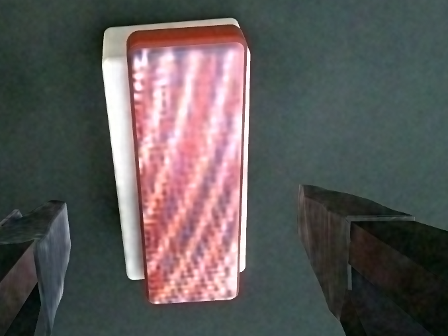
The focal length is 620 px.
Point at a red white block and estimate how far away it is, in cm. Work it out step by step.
Position in the image: (163, 161)
Endpoints: (113, 167), (248, 157)
Size in the image = √((248 - 113)² + (167 - 157)²) = 135 px
Actual size ≈ 3.4 cm
Depth = focal length · actual size / size in the image = 620 · 3.4 / 135 = 15.6 cm
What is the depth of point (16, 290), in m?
0.105
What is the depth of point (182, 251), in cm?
15.9
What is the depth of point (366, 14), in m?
0.158
